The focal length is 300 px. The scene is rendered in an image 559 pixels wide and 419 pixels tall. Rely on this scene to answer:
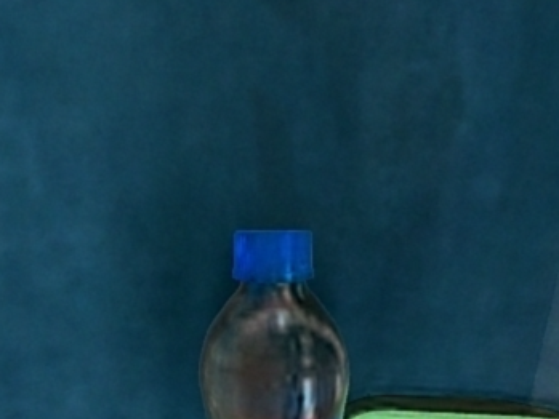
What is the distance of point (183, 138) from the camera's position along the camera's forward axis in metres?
0.146

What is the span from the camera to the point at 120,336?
137 mm

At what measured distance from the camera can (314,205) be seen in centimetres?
14.6

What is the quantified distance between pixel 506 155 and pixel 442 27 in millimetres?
63

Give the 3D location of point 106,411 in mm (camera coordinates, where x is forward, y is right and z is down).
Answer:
(133, -91, 107)

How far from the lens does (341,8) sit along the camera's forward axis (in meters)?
0.153

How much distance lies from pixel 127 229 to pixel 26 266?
0.053 metres

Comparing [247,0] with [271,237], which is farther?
[247,0]

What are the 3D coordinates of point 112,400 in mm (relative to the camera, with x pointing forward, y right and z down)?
(133, -87, 100)

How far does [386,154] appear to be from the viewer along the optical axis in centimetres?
14.9

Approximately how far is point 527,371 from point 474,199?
0.094 metres

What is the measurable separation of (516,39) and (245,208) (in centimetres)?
13.8

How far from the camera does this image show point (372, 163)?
0.486 ft

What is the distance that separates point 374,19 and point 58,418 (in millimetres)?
244

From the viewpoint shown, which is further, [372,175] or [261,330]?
[372,175]

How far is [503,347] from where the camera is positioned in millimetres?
142

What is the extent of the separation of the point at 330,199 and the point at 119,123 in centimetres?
10.2

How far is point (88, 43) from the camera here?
0.149 m

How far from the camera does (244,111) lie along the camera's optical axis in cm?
14.8

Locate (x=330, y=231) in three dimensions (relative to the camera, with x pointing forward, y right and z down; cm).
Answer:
(14.5, 2.4, 1.4)

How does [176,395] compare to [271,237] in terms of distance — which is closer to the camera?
[271,237]
